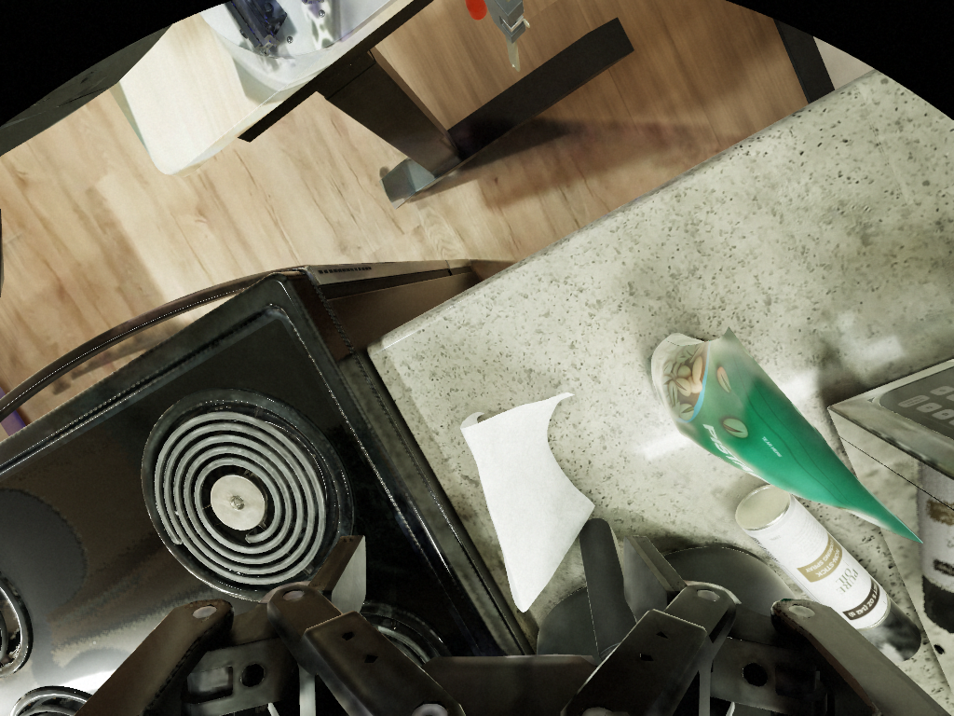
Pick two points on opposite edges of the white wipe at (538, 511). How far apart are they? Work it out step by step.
Real size ≈ 14.4 cm
Edges: (516, 407), (553, 575)
Apparent size = √((553 - 516)² + (575 - 407)²) = 172 px
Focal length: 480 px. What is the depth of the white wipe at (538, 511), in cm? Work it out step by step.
Depth = focal length · real size / apparent size = 480 · 14.4 / 172 = 40.2 cm
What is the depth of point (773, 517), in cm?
41.7
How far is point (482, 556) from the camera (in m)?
0.518
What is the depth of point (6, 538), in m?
0.559
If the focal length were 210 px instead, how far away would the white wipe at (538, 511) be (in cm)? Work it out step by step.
Depth = focal length · real size / apparent size = 210 · 14.4 / 172 = 17.6 cm
